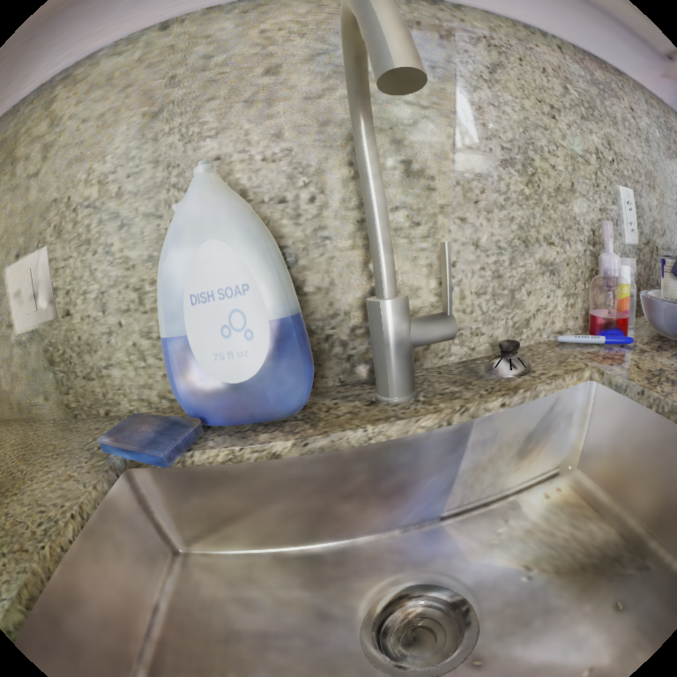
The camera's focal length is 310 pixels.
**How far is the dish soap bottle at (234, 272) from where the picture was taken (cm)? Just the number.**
26

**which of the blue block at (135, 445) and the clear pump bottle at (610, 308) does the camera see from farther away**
clear pump bottle

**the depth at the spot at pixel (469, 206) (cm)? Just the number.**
34

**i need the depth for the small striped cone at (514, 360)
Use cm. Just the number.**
32

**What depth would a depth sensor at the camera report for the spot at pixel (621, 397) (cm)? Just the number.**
25

